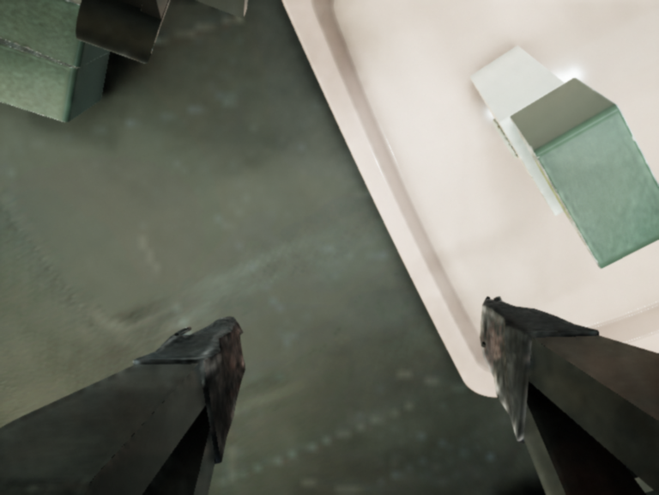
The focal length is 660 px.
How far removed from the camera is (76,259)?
1.012 ft

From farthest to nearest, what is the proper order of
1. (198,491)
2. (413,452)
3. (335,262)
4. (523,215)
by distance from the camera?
(413,452), (335,262), (523,215), (198,491)

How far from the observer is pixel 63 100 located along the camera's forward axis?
0.238m

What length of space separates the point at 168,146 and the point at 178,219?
34 mm

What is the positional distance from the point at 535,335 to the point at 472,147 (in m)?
0.163

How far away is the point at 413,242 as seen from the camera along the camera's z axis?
278mm

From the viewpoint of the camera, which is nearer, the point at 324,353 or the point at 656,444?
the point at 656,444

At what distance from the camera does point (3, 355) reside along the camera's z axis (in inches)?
13.19

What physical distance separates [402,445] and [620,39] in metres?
0.217

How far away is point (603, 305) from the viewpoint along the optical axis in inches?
11.66

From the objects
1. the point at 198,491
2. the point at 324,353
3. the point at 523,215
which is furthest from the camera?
the point at 324,353

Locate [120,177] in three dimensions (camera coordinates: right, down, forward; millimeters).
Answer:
(-91, -30, 289)

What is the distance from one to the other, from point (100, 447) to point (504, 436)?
0.291 metres

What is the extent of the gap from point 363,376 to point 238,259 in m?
0.086

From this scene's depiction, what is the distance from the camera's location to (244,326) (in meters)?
0.319

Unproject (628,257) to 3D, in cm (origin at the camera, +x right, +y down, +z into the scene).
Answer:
(12.8, 0.4, 28.5)

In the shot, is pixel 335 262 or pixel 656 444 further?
pixel 335 262

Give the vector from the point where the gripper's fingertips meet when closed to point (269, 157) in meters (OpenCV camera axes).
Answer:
(-0.032, -0.054, 0.134)

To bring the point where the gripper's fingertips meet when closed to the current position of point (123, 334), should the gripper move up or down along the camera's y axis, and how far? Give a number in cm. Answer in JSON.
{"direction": "down", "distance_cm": 2.7}

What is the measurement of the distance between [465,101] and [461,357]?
114 millimetres

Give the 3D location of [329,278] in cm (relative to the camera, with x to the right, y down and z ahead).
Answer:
(0.0, 1.4, 30.5)

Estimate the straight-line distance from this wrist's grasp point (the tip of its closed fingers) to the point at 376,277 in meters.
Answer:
0.157

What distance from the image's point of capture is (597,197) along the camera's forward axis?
16.0cm

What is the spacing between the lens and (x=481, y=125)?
0.868ft

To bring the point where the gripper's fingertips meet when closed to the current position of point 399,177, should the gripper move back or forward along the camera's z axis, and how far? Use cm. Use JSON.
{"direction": "forward", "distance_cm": 12.8}

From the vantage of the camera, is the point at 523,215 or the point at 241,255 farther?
the point at 241,255

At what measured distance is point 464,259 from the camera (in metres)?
0.291
